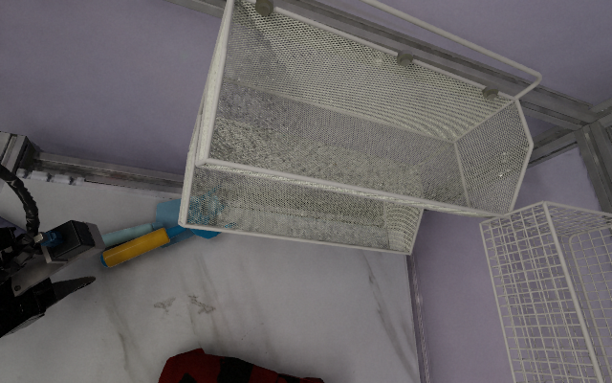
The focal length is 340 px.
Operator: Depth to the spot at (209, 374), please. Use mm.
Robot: 437
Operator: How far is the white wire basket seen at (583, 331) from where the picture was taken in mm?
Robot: 281
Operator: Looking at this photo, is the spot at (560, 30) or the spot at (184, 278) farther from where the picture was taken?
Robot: spot at (184, 278)
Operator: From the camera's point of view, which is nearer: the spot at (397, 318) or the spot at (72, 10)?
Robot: spot at (72, 10)
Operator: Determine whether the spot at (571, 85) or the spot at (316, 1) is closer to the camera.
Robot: spot at (316, 1)
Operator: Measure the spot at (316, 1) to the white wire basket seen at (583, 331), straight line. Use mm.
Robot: 365
